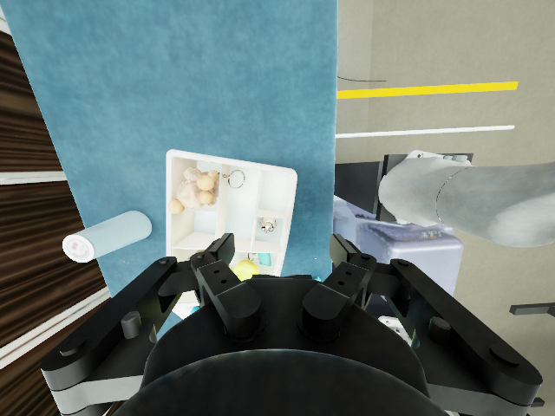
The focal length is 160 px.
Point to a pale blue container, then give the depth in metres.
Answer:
(129, 227), 0.395 metres

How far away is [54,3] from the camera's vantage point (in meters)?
0.336

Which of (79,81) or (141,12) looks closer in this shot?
(141,12)

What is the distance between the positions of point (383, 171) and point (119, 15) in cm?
68.1

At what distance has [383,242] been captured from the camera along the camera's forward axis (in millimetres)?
478

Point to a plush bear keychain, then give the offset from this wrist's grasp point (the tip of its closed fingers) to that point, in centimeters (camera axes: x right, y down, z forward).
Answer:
[205,183], offset (-8.4, -5.8, 3.0)

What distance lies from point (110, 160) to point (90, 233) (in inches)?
7.74

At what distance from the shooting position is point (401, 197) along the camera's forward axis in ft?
1.180

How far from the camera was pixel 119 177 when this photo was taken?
0.423 m

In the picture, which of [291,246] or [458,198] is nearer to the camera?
[458,198]

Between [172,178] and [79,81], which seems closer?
[172,178]

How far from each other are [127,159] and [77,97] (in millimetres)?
161

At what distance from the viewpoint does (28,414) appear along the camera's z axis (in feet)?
1.681

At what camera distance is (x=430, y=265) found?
0.449 metres

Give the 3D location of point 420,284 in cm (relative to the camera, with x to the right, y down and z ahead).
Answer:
(6.6, 3.5, 7.5)

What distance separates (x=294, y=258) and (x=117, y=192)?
0.514 m

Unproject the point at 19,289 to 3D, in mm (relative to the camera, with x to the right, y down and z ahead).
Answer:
(-840, 264, 529)

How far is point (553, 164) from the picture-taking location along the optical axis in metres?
0.179

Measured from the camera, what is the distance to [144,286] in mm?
74
